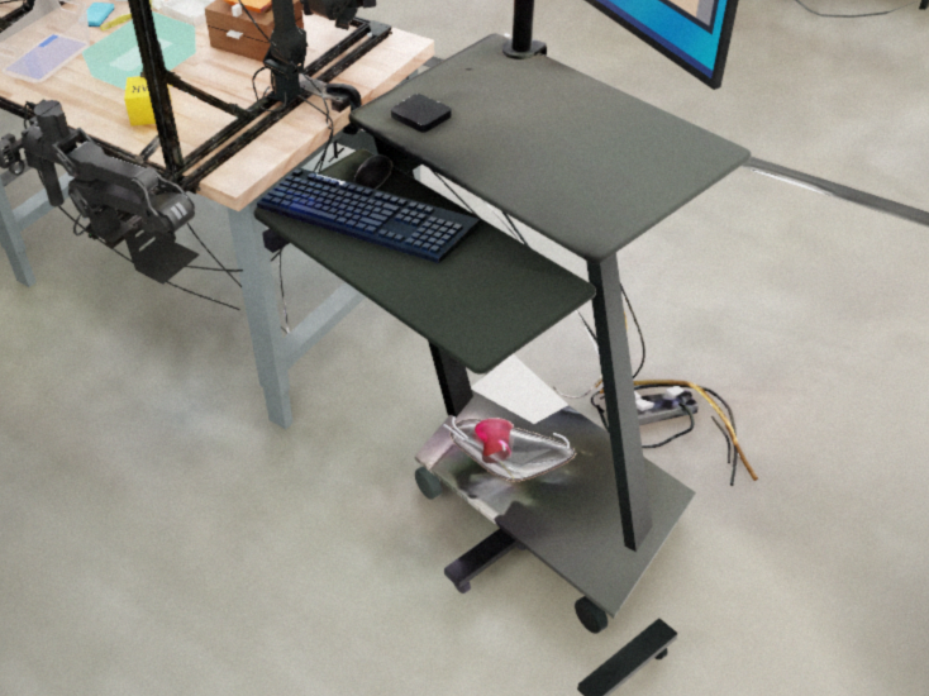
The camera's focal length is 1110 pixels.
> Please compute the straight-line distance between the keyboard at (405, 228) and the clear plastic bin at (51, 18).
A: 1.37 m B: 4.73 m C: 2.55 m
A
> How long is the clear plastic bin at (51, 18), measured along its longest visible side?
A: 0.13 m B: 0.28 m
B
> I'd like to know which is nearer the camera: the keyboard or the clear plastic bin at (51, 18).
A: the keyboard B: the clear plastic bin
A
